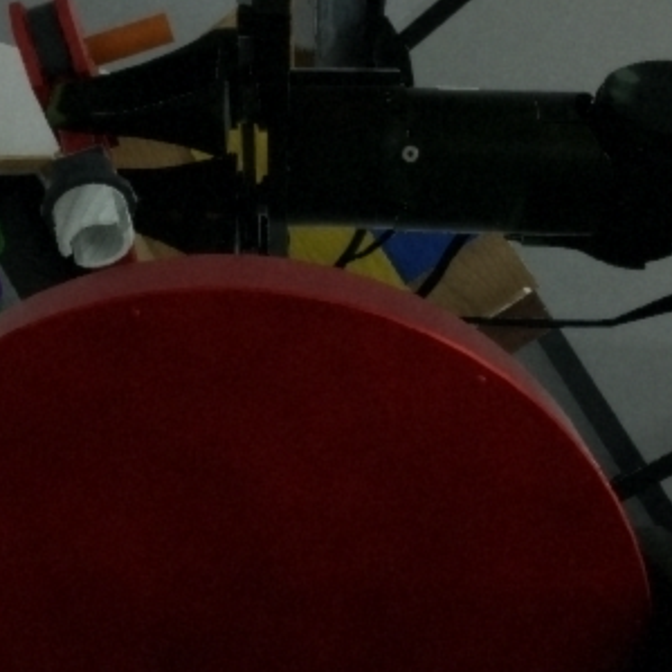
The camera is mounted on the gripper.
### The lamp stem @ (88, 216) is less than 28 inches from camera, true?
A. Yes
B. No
A

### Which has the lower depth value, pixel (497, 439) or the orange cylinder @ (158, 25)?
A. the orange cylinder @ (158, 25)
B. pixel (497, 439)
B

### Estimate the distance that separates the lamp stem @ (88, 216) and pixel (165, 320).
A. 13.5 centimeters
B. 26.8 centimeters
B

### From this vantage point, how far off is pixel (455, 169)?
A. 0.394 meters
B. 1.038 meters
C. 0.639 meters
A

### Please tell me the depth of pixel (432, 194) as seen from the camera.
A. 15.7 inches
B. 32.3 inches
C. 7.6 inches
A

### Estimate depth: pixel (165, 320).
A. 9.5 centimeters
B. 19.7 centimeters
A

